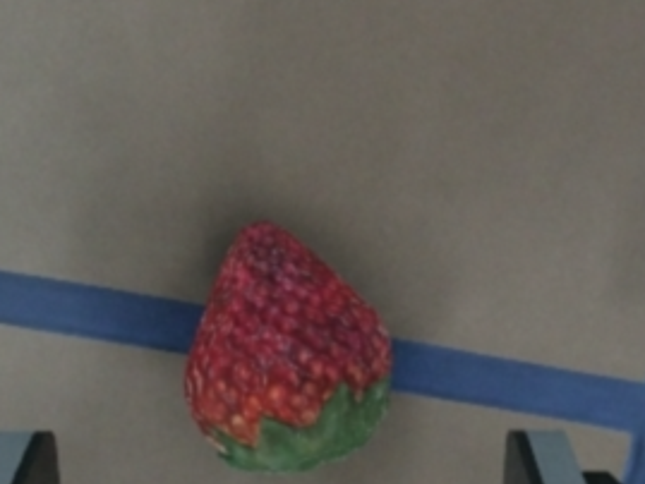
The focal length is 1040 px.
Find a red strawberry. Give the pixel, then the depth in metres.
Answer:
[267,336], 0.153 metres

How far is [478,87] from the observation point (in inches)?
6.45

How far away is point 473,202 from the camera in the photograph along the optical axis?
6.79 inches

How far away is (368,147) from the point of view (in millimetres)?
168

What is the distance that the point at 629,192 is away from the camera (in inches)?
6.77

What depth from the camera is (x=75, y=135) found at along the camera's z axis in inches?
6.56

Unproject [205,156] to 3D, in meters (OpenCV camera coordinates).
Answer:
(-0.019, -0.014, 0.169)

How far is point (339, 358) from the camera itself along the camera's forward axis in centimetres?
15.4

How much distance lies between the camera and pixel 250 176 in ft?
0.56

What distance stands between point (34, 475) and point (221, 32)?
7.0cm

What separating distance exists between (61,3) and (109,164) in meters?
0.03

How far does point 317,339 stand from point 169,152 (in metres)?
0.04

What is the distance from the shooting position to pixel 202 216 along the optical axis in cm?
17.3

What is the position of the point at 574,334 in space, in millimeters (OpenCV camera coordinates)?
(44, 16, 183)
